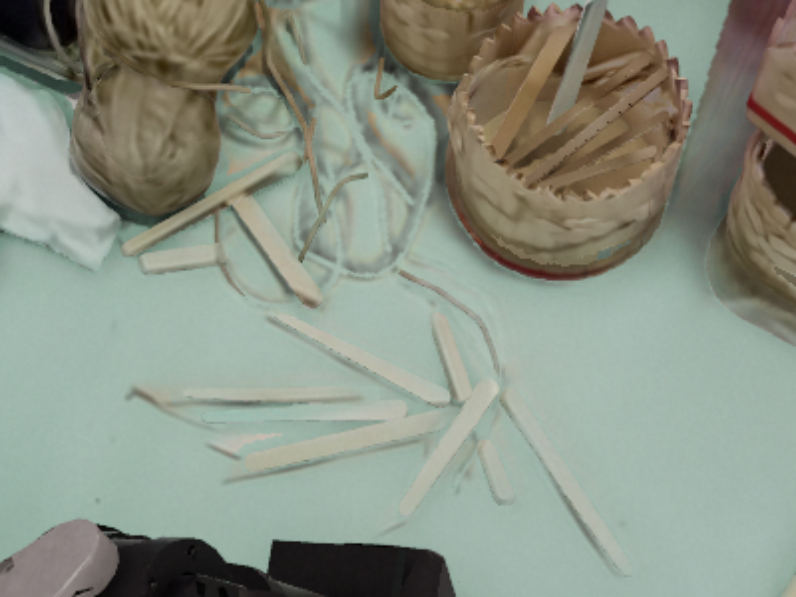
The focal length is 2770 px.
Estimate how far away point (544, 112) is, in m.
1.276
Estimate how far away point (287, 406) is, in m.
1.249
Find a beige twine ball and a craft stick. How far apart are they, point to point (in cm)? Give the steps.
Beige twine ball: pixel (170, 118), depth ≈ 122.3 cm
Craft stick: pixel (456, 369), depth ≈ 124.9 cm
Difference in the image plane ≈ 16.8 cm
Depth difference = 124.9 - 122.3 = 2.6 cm
Distance = √(difference in the image plane² + depth difference²) = √(16.8² + 2.6²) = 17.0 cm
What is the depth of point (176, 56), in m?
1.241
